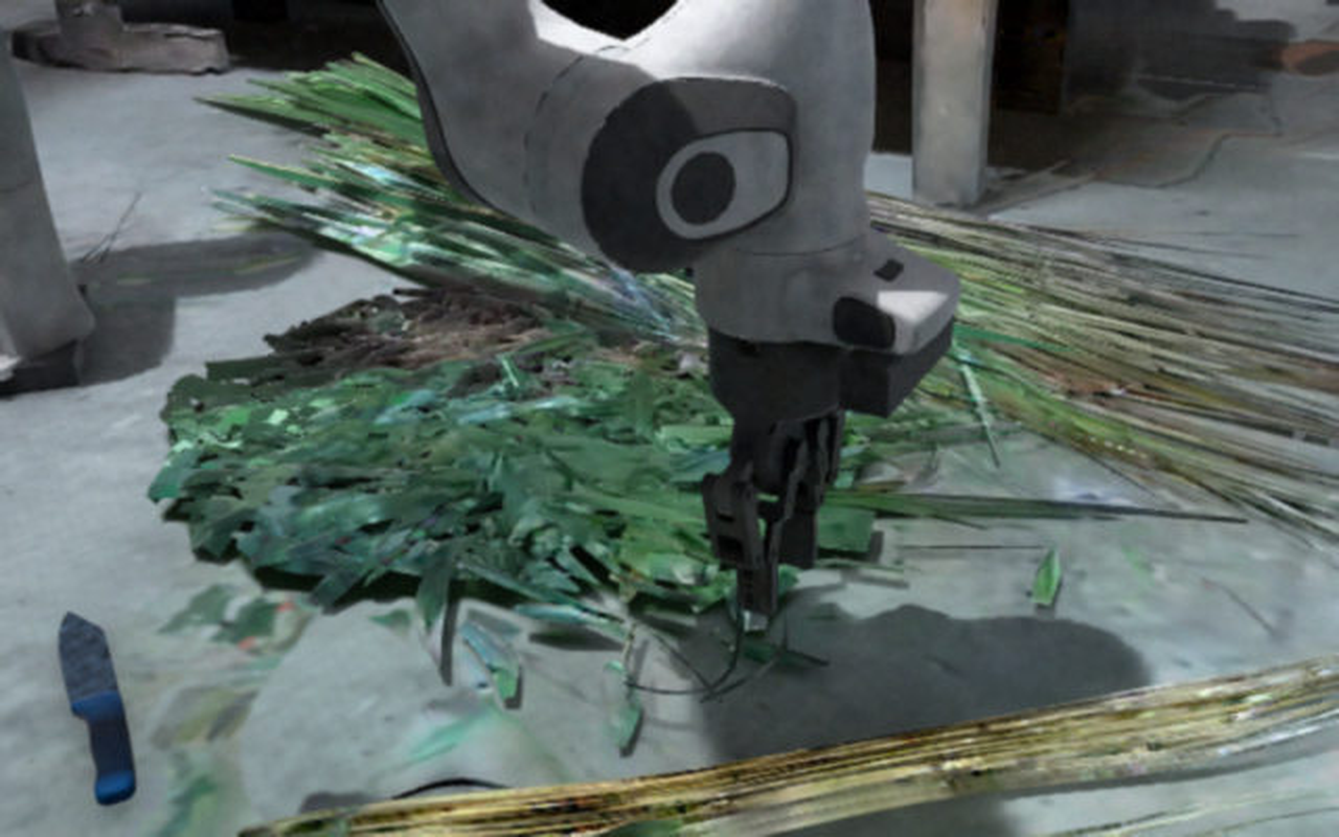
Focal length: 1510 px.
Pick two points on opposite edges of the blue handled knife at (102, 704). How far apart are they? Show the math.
Physical span ~ 2.9 cm
Edges: (71, 713), (123, 699)
Apparent span = sqrt((123 - 71)**2 + (713 - 699)**2) = 54 px
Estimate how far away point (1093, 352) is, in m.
1.228
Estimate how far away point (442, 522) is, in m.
0.993
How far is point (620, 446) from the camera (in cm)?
103.7
